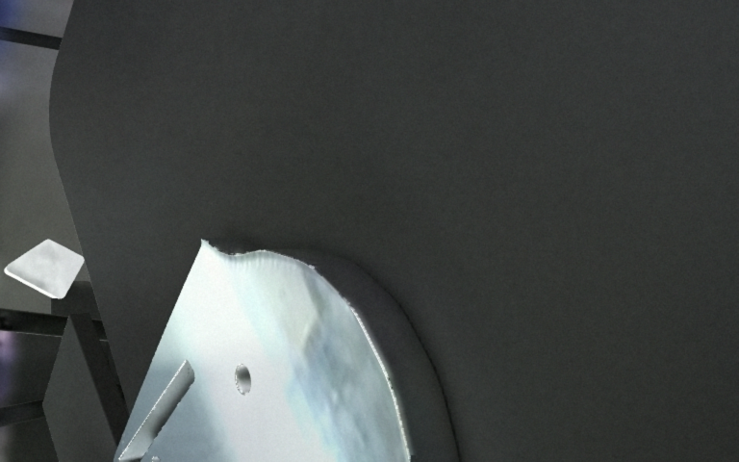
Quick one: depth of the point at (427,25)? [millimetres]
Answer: It's 220 mm away.
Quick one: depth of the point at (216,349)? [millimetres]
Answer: It's 281 mm away.
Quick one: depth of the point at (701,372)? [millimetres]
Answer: It's 157 mm away.
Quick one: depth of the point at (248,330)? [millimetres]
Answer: It's 263 mm away.
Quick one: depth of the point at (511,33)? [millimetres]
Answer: It's 196 mm away.
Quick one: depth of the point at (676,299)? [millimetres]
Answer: It's 161 mm away.
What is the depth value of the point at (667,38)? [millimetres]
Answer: About 162 mm from the camera.
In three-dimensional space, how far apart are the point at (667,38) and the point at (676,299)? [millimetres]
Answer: About 57 mm.
